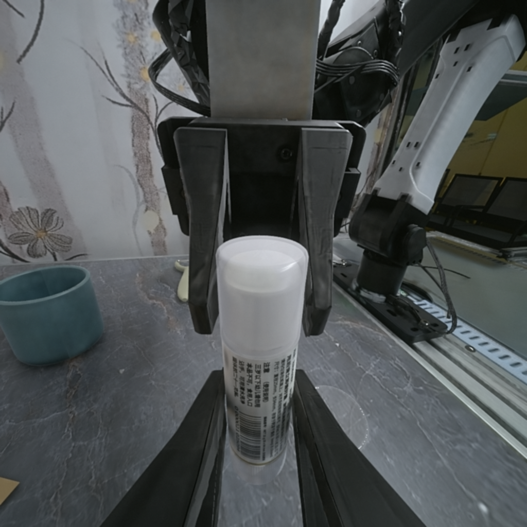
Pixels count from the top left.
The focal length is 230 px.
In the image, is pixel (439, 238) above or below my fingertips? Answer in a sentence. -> Pixel (439, 238) appears above the fingertips in the image.
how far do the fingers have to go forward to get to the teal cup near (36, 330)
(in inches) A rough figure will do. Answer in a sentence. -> I'd say 4 inches.
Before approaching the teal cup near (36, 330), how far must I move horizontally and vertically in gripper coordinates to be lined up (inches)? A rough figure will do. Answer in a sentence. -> It's 8 inches to the left and 2 inches down in the gripper's frame.
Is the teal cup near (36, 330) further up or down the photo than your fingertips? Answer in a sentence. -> The teal cup near (36, 330) is further up in the photo.
